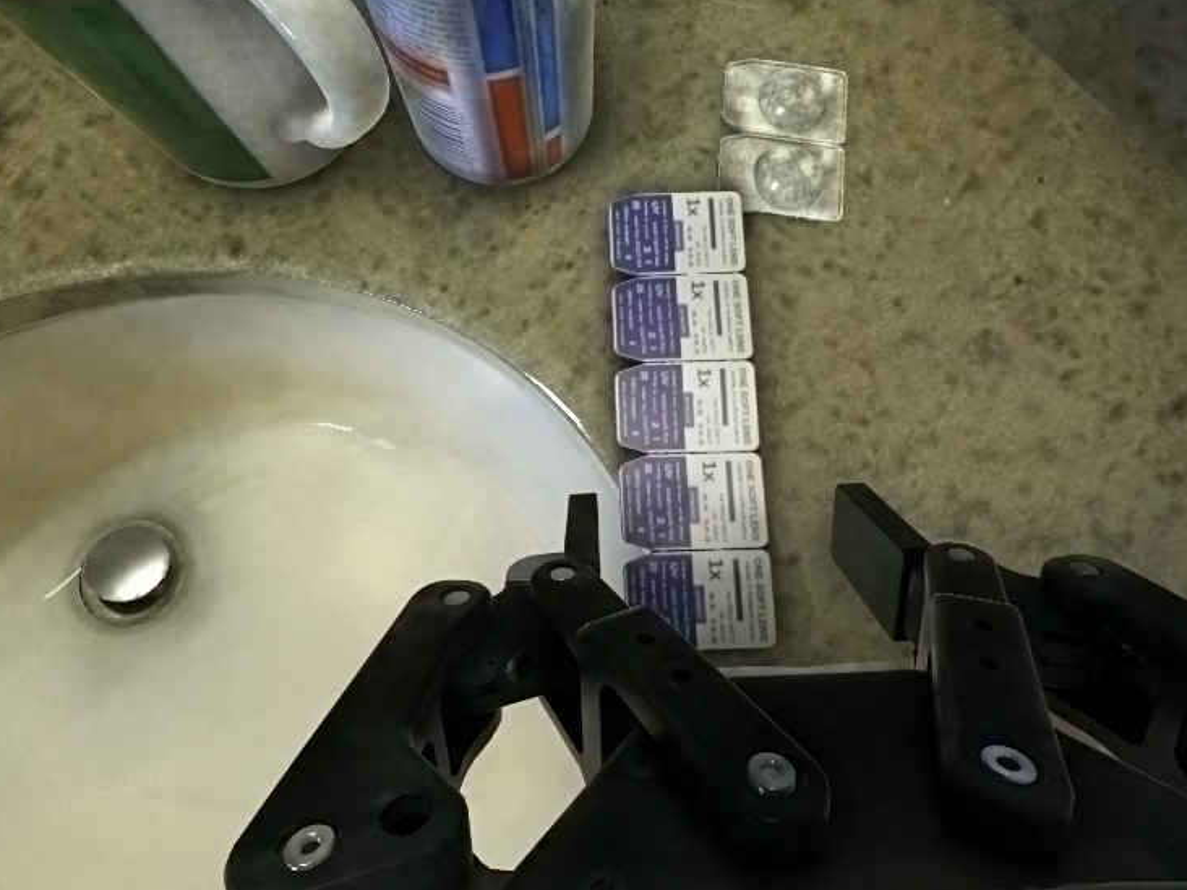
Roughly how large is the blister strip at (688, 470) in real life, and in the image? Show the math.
Actual span ≈ 14.6 cm
Edge pixels: (666, 193), (703, 649)
Span in pixels = √((703 − 666)² + (649 − 193)²) = 457 px
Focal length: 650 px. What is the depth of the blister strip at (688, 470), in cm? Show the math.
Depth = focal length × actual span ÷ span in pixels = 650 × 14.6 ÷ 457 = 20.8 cm
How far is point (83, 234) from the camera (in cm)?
21.8
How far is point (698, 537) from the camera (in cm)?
19.7
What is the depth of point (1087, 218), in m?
0.231
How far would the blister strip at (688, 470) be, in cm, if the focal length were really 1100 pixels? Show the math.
Depth = focal length × actual span ÷ span in pixels = 1100 × 14.6 ÷ 457 = 35.1 cm
